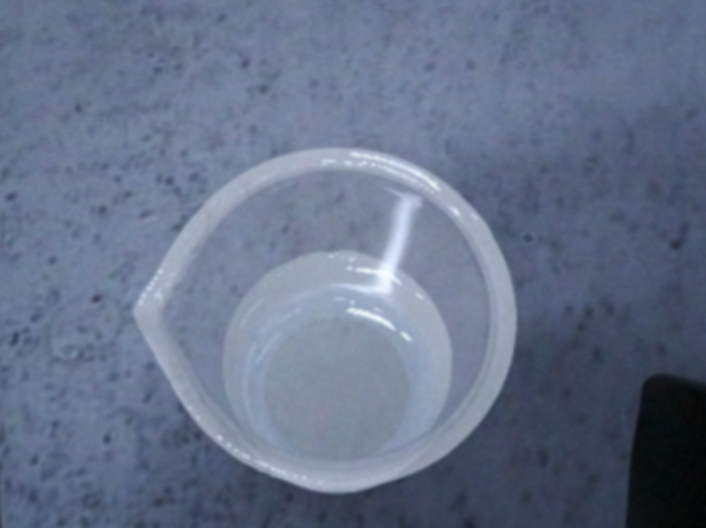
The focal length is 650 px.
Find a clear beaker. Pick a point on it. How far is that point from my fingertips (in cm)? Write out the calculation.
Where the fingertips would meet: pixel (322, 450), depth ≈ 7.7 cm
Clear beaker: pixel (285, 351), depth ≈ 12.3 cm
Ahead = object depth - fingertip depth = 12.3 - 7.7 = 4.6 cm
Right of the fingertips ≈ -0.7 cm
Down from the fingertips ≈ -0.4 cm
Straight-line distance = sqrt(ahead^2 + right^2 + down^2) = sqrt(4.6^2 + (-0.7)^2 + (-0.4)^2) = 4.7 cm
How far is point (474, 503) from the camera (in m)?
0.135
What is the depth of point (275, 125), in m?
0.174
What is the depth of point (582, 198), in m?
0.164
